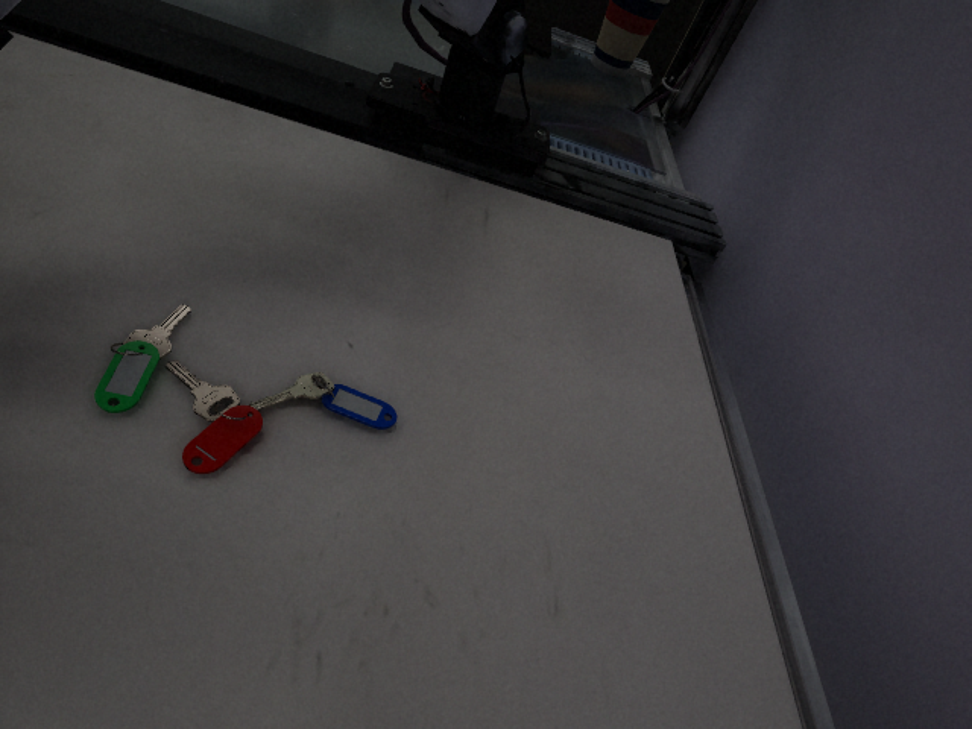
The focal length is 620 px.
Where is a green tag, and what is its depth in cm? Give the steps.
Position in the image: (138, 369)
Endpoints: (108, 367), (147, 386)
Apparent size = sqrt((147 - 108)**2 + (386 - 367)**2) = 43 px
True size ~ 2.4 cm
Depth = focal length * true size / apparent size = 620 * 2.4 / 43 = 34.6 cm
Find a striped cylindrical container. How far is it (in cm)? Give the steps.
Position in the image: (621, 25)
Endpoints: (604, 18), (645, 41)
Apparent size = sqrt((645 - 604)**2 + (41 - 18)**2) = 47 px
True size ~ 7.2 cm
Depth = focal length * true size / apparent size = 620 * 7.2 / 47 = 95.0 cm
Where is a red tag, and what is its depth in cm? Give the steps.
Position in the image: (230, 432)
Endpoints: (188, 469), (258, 410)
Apparent size = sqrt((258 - 188)**2 + (469 - 410)**2) = 92 px
True size ~ 4.9 cm
Depth = focal length * true size / apparent size = 620 * 4.9 / 92 = 33.0 cm
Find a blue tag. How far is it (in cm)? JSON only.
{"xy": [365, 412], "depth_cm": 38.5}
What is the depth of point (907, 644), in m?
0.375
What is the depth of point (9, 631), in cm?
25.9
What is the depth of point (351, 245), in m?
0.497
